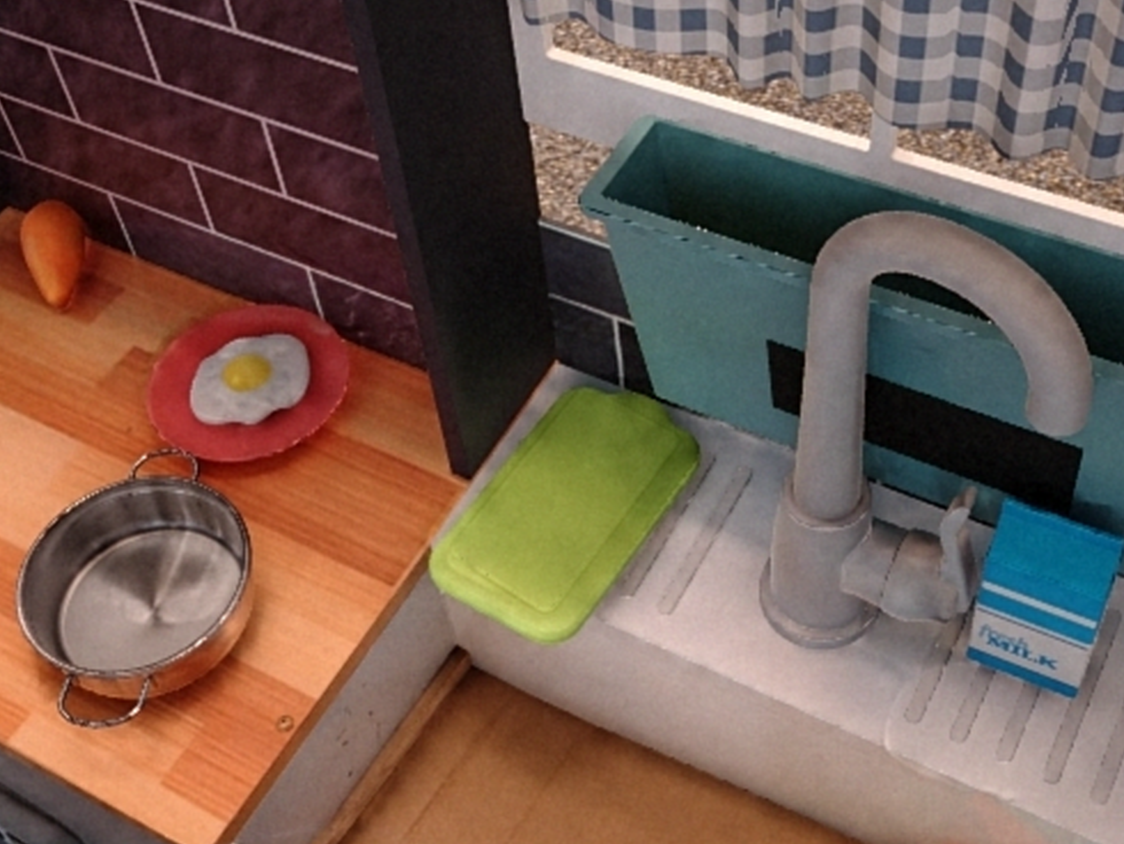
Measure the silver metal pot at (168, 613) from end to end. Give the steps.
True size ≈ 9.6 cm
Edge pixels: (39, 654), (243, 518)
Size in the image = √((243 - 39)² + (654 - 518)²) = 245 px
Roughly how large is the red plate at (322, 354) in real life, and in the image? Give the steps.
True size ≈ 9.7 cm
Edge pixels: (147, 383), (348, 383)
Size in the image = 348 - 147 = 201 px
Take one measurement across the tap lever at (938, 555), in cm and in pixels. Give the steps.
True size ≈ 2.9 cm
Edge pixels: (896, 555), (972, 555)
Size in the image = 972 - 896 = 76 px
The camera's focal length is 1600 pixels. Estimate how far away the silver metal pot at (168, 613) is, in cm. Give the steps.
Depth = focal length · true size / size in the image = 1600 · 9.6 / 245 = 62.7 cm
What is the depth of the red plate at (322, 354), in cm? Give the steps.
Depth = focal length · true size / size in the image = 1600 · 9.7 / 201 = 77.2 cm
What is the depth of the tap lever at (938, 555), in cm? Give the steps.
Depth = focal length · true size / size in the image = 1600 · 2.9 / 76 = 61.1 cm
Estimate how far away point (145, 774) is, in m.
0.637
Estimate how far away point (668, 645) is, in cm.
65.4
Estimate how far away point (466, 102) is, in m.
0.600
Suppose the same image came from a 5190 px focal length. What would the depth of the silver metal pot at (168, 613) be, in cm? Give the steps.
Depth = focal length · true size / size in the image = 5190 · 9.6 / 245 = 203.4 cm
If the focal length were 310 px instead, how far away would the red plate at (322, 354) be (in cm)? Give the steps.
Depth = focal length · true size / size in the image = 310 · 9.7 / 201 = 15.0 cm
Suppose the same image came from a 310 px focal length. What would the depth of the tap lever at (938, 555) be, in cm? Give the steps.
Depth = focal length · true size / size in the image = 310 · 2.9 / 76 = 11.8 cm
